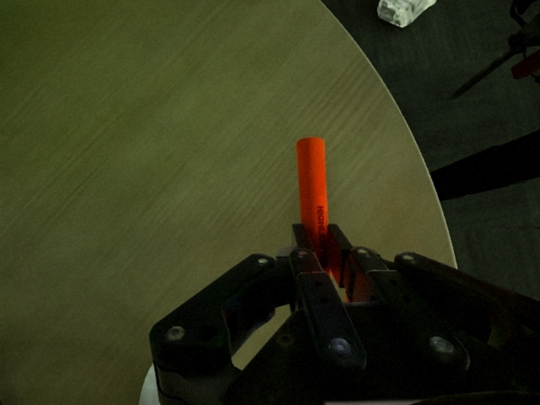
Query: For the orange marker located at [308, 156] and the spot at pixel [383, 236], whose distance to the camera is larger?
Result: The spot at pixel [383, 236].
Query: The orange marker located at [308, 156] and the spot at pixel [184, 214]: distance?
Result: 11.2 cm.
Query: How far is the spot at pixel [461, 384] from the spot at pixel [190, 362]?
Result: 6.8 cm.
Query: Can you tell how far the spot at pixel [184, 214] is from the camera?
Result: 22.1 cm.
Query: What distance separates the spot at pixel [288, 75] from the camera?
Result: 23.8 cm.
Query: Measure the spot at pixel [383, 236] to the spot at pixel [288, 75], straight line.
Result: 15.6 cm.
